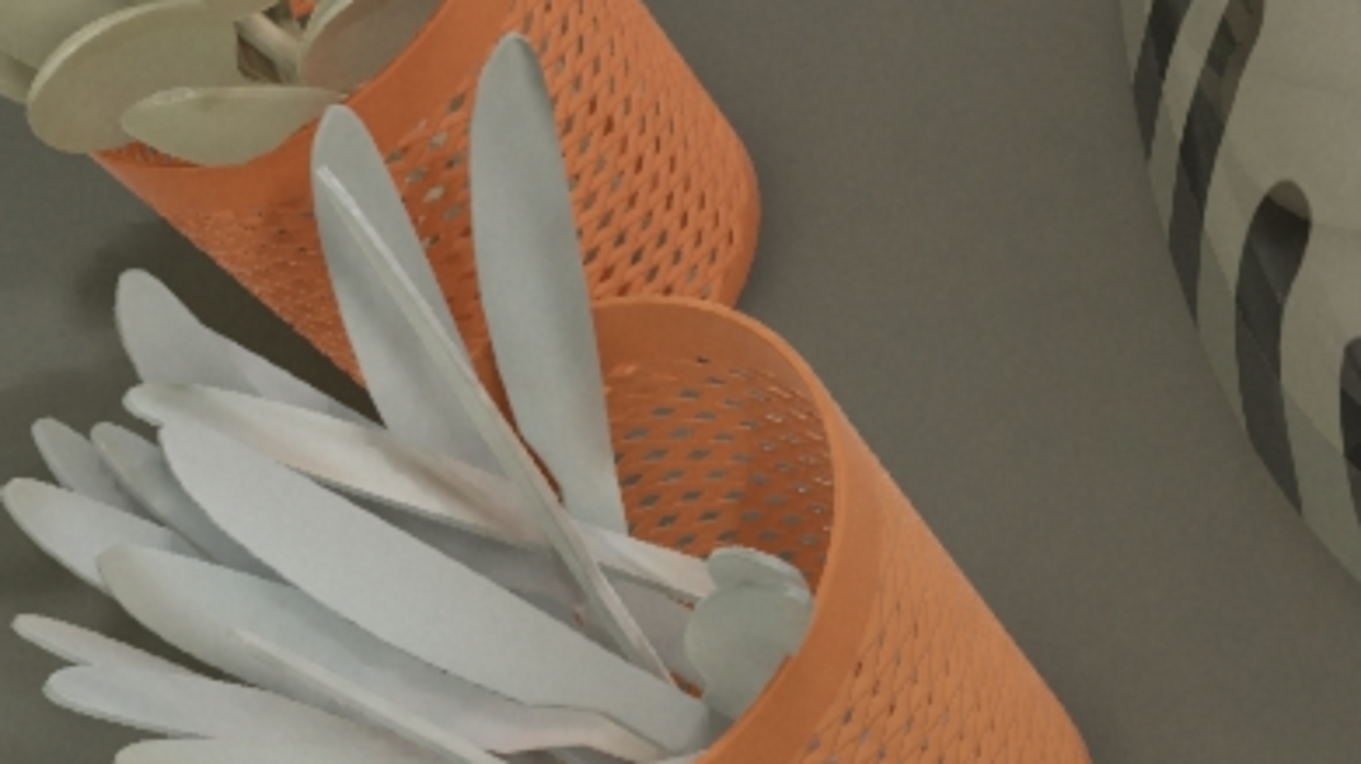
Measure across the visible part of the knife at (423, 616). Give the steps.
Real size ≈ 1.5 cm
Endpoints: (404, 651), (454, 562)
Size in pixels = sqrt((454 - 404)^2 + (651 - 562)^2) = 102 px
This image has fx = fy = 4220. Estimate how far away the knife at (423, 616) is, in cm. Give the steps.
Depth = focal length * real size / size in pixels = 4220 * 1.5 / 102 = 62.1 cm
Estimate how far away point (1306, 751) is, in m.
0.672
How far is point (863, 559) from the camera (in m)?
0.601
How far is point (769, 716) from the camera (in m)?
0.586
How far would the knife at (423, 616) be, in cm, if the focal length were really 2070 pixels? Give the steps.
Depth = focal length * real size / size in pixels = 2070 * 1.5 / 102 = 30.4 cm
